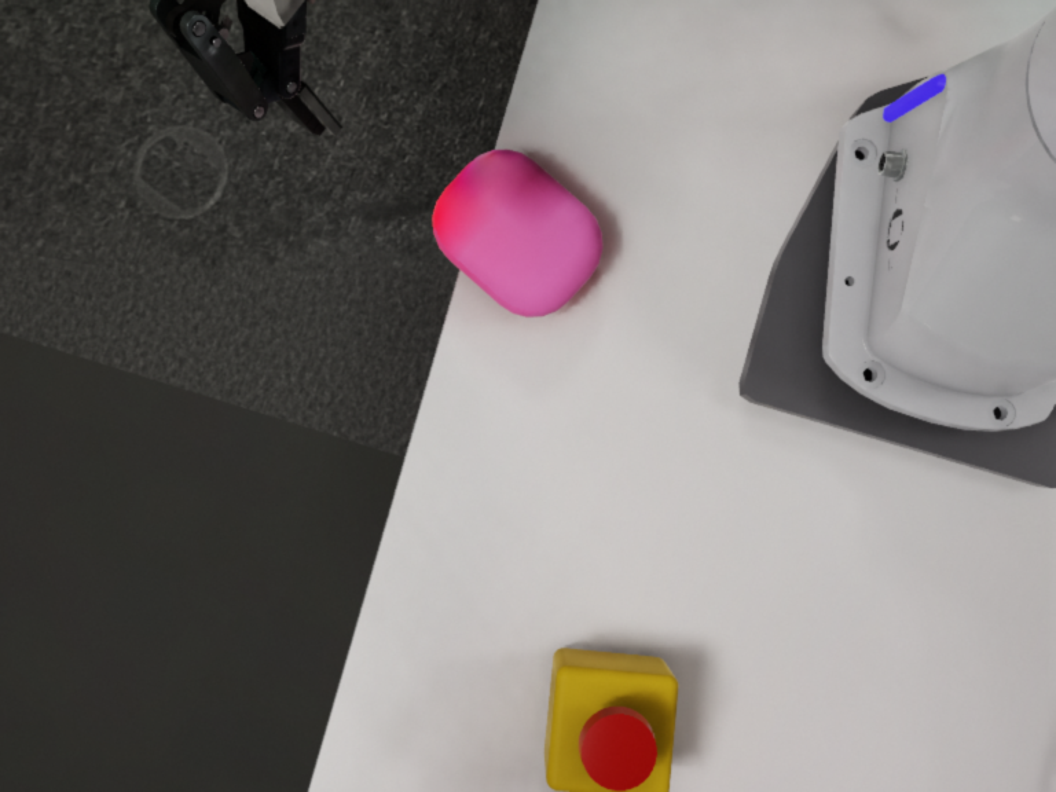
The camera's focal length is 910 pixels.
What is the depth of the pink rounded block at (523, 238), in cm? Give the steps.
Physical size ≈ 10.1 cm
Edge pixels: (455, 177), (580, 289)
Apparent size = √((580 - 455)² + (289 - 177)²) = 168 px
Depth = focal length · physical size / apparent size = 910 · 10.1 / 168 = 54.7 cm
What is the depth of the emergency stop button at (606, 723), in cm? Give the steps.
Physical size ≈ 7.3 cm
Edge pixels: (547, 718), (674, 729)
Apparent size = √((674 - 547)² + (729 - 718)²) = 127 px
Depth = focal length · physical size / apparent size = 910 · 7.3 / 127 = 52.3 cm
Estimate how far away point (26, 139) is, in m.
1.339
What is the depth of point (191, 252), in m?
1.333
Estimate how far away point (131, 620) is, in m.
1.305
